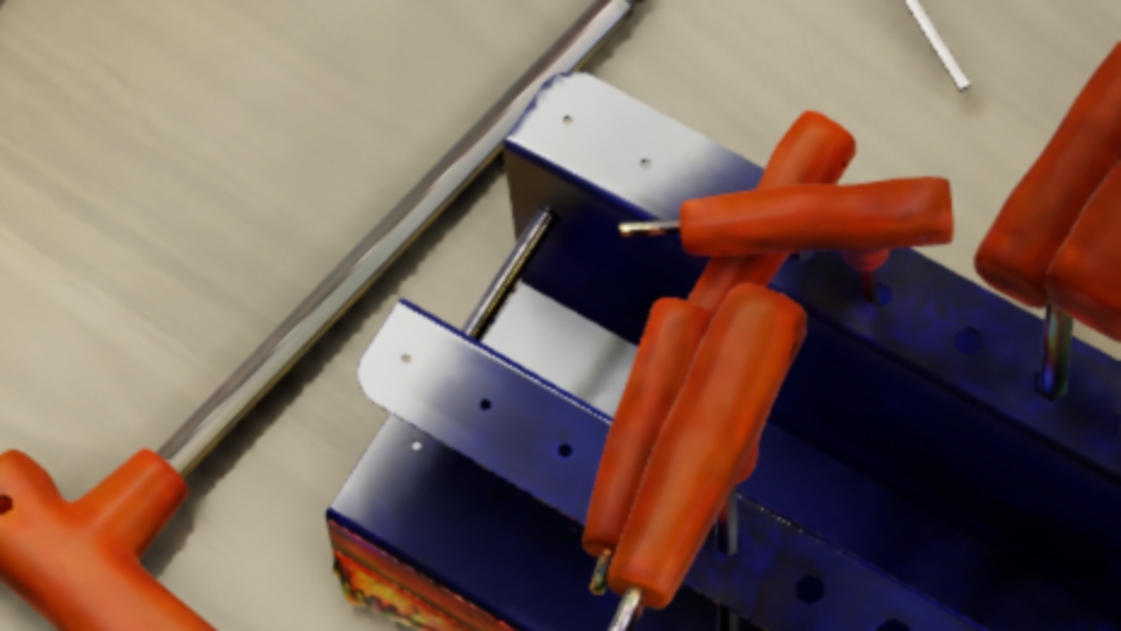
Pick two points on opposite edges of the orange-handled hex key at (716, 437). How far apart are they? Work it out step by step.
Physical size ≈ 7.3 cm
Endpoints: (654, 607), (770, 290)
Size in pixels = √((770 - 654)² + (607 - 290)²) = 338 px
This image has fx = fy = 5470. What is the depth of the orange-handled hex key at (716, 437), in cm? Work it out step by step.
Depth = focal length × physical size / size in pixels = 5470 × 7.3 / 338 = 118.1 cm
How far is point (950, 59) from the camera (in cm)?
132.5
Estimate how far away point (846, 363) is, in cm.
124.0
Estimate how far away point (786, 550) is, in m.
1.206
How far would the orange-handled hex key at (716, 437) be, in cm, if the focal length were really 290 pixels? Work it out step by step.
Depth = focal length × physical size / size in pixels = 290 × 7.3 / 338 = 6.3 cm
